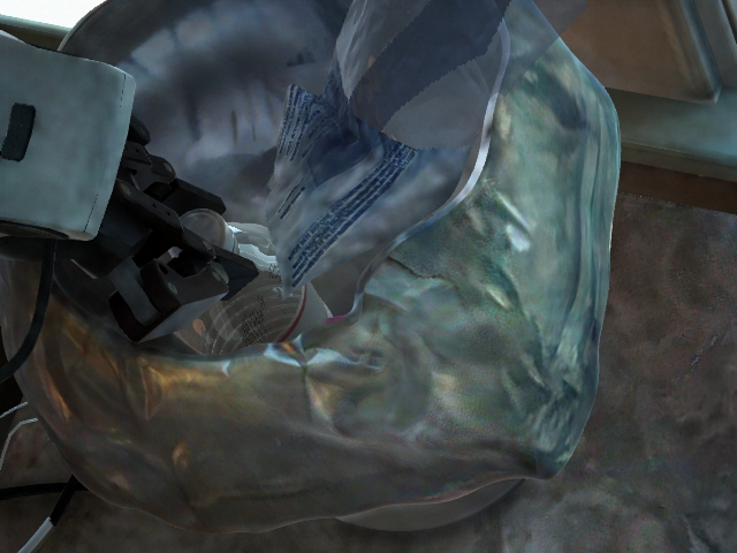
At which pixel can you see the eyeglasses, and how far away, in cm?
(10, 492), 144.0 cm

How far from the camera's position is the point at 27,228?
3.423 ft

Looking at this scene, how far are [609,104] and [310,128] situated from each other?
0.451ft

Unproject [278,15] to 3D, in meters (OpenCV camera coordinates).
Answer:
(-0.041, -0.119, 1.295)

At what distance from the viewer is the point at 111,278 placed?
44.63 inches

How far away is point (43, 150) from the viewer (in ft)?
3.38

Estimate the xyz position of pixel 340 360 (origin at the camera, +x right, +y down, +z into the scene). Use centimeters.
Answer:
(-1.1, 3.3, 113.7)

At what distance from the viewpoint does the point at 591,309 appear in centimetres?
119.6

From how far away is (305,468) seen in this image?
3.931ft

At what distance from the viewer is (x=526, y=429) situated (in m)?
1.17

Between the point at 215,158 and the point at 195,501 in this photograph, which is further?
the point at 215,158

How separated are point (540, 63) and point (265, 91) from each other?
195mm

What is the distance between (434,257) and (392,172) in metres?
0.05

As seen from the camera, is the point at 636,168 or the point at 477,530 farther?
the point at 636,168

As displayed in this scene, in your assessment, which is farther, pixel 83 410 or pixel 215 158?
pixel 215 158

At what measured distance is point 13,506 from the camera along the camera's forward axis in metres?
1.46

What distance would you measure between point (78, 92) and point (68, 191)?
0.120 ft

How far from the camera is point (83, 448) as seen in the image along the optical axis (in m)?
1.23
